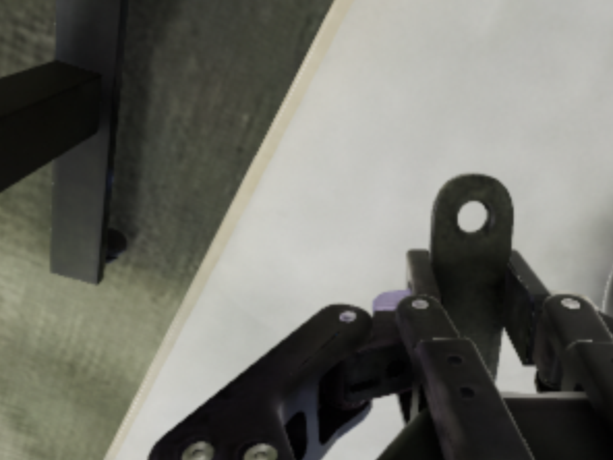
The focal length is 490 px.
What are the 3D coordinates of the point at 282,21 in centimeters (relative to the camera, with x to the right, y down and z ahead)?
(-2.8, -27.7, 64.8)

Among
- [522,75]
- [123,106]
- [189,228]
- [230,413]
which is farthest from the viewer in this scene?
[189,228]

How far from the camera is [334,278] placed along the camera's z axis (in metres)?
0.303

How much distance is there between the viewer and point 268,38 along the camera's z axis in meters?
0.662

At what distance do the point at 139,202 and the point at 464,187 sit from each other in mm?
751

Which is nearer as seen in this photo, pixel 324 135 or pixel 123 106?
pixel 324 135

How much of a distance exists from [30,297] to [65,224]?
0.274 metres

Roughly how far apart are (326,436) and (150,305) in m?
0.875

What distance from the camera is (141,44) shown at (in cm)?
69.4

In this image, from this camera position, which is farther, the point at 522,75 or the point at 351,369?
the point at 522,75

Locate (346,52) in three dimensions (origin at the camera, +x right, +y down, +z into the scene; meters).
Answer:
(0.021, -0.086, 0.233)

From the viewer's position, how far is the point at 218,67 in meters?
0.693

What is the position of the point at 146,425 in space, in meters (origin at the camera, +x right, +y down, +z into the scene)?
(-0.120, 0.150, 0.398)

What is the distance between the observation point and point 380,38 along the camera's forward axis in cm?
22.8

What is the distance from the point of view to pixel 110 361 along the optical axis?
1025 millimetres

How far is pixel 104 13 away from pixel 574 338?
0.644 metres

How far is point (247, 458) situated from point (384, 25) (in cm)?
20.2

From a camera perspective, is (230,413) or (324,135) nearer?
(230,413)

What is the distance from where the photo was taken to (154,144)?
0.768 metres

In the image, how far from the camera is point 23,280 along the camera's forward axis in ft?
3.097

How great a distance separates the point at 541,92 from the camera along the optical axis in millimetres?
228

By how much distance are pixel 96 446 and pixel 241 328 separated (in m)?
1.025

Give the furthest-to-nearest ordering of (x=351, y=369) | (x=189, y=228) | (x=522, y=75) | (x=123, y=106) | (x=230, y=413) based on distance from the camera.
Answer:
(x=189, y=228) > (x=123, y=106) > (x=522, y=75) > (x=351, y=369) > (x=230, y=413)
